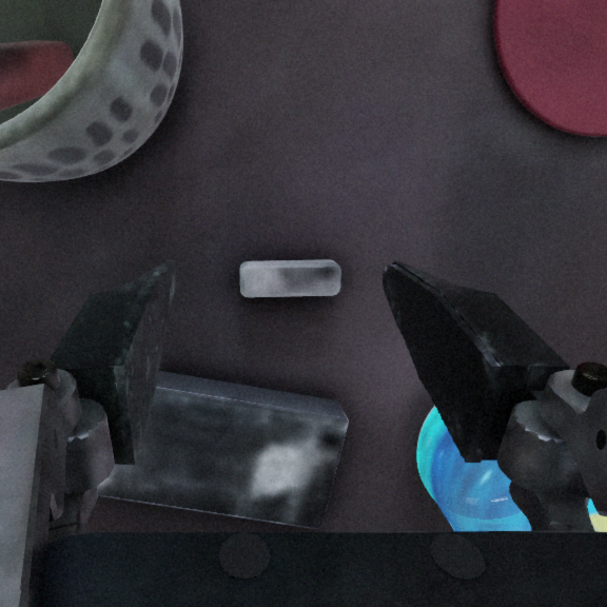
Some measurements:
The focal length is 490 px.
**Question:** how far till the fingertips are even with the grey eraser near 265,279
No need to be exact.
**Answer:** I'd say 5 cm.

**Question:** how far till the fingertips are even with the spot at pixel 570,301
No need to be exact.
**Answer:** I'd say 6 cm.

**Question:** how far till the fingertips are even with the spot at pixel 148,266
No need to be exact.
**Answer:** I'd say 6 cm.

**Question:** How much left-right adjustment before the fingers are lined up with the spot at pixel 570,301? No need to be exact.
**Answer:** Approximately 13 cm to the right.

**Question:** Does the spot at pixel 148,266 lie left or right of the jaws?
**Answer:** Looks like left.

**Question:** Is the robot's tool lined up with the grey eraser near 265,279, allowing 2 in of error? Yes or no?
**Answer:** yes

